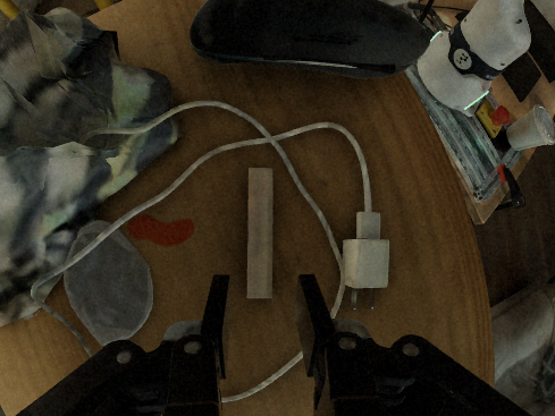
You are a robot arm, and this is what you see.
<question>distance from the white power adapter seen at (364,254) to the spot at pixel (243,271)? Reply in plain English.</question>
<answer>Straight line: 7.7 centimeters.</answer>
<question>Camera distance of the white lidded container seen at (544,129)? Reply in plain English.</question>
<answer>Close to 37.0 centimeters.</answer>
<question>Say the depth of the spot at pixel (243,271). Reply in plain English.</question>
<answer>The spot at pixel (243,271) sits about 17.2 centimeters away.</answer>
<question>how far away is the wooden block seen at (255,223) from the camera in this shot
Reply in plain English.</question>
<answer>The wooden block seen at (255,223) sits about 15.3 centimeters away.</answer>
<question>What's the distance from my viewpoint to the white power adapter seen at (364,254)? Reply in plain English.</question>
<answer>I'd estimate 15.5 centimeters.</answer>
